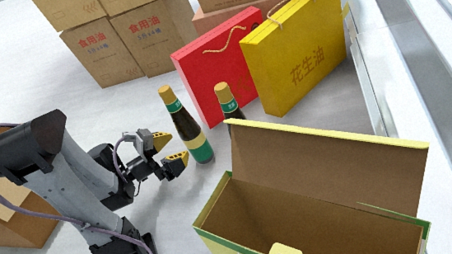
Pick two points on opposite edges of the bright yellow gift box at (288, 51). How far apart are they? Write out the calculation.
True size ~ 36.5 cm
Edge pixels: (254, 84), (340, 3)
Size in pixels = sqrt((340 - 254)**2 + (84 - 3)**2) = 118 px
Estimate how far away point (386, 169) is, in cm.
31.5
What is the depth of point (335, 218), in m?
0.386
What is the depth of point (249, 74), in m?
0.965
